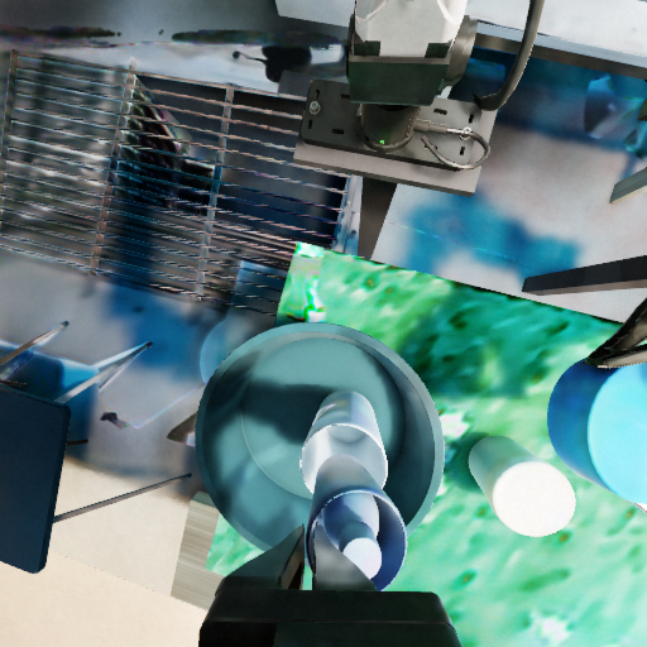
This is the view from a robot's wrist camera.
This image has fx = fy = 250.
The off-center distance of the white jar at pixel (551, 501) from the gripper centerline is 22.8 cm to the right.
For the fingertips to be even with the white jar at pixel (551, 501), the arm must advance 10.7 cm.
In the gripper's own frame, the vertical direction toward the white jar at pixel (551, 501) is down.
